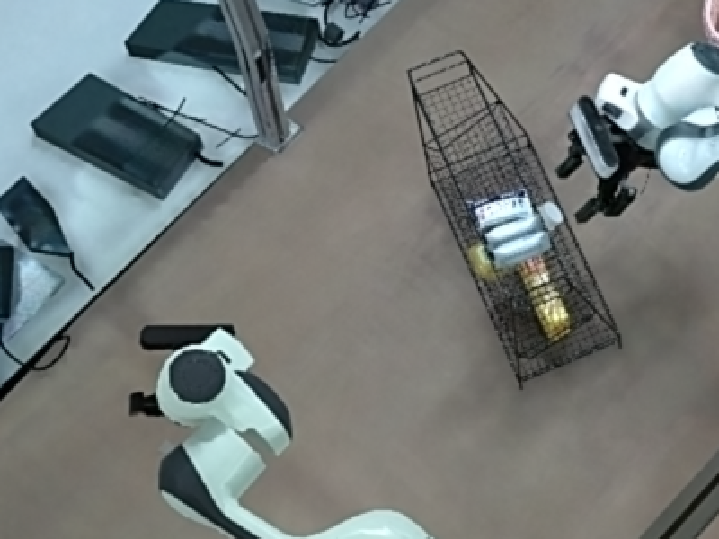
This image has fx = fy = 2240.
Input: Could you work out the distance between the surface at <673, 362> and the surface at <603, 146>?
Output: About 1.7 feet, straight-line.
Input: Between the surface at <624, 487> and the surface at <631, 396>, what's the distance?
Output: About 0.5 feet, straight-line.
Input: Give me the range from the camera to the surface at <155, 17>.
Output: Around 12.8 feet.
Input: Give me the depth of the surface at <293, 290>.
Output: Its depth is about 12.2 feet.
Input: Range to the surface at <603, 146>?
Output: It's roughly 10.7 feet from the lens.
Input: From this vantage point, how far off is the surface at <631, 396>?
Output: The depth is 11.8 feet.
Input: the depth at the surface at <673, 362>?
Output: 11.9 feet, roughly.
